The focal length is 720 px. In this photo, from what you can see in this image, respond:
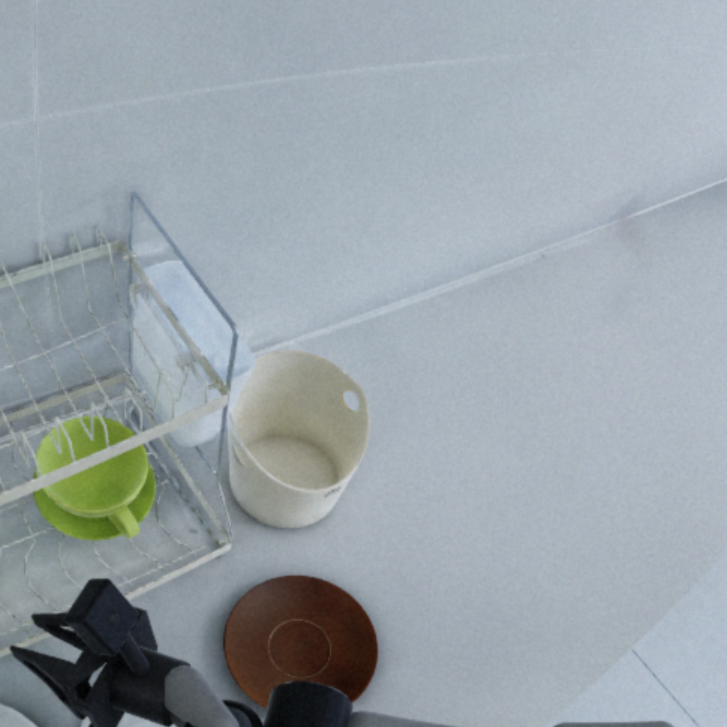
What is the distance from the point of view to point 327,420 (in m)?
0.82

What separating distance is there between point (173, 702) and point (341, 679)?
0.764ft

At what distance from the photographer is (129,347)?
73.6cm

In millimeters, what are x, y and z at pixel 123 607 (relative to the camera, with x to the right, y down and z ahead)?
(-169, 178, 477)

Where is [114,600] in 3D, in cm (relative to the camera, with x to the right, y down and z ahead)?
(-17.4, 17.1, 47.2)

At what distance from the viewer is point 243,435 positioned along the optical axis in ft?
2.67

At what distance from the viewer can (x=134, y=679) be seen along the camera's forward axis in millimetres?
494

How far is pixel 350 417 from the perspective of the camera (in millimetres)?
793

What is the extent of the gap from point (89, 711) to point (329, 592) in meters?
0.31

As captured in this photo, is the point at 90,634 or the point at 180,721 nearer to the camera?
the point at 90,634

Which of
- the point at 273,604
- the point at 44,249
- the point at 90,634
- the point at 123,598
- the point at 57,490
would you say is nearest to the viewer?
the point at 90,634

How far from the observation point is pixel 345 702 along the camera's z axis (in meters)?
0.50

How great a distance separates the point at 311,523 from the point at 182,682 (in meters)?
0.32

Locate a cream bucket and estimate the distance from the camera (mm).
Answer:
(315,436), 851 mm

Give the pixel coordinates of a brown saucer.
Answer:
[296,616]

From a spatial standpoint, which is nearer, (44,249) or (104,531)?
(44,249)

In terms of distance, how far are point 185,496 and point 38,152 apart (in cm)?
40.8

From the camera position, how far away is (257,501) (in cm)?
74.3

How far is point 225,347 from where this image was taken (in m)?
0.65
